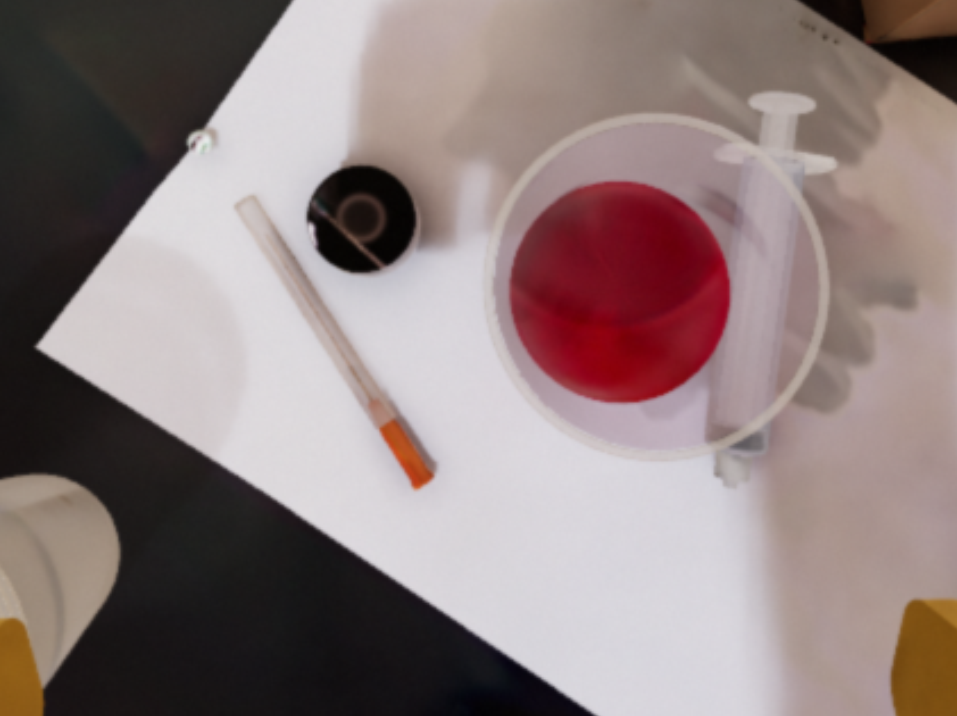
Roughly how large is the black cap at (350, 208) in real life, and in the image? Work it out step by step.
Physical span ≈ 3.2 cm
Edge pixels: (322, 180), (404, 262)
Span in the image = √((404 - 322)² + (262 - 180)²) = 116 px
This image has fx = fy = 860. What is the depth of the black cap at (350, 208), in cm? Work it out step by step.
Distance from the camera = focal length · physical span / span in the image = 860 · 3.2 / 116 = 23.7 cm
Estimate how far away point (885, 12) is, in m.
0.26
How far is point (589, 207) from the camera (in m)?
0.21
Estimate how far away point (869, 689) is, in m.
0.25
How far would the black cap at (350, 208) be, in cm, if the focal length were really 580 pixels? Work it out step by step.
Distance from the camera = focal length · physical span / span in the image = 580 · 3.2 / 116 = 16.0 cm
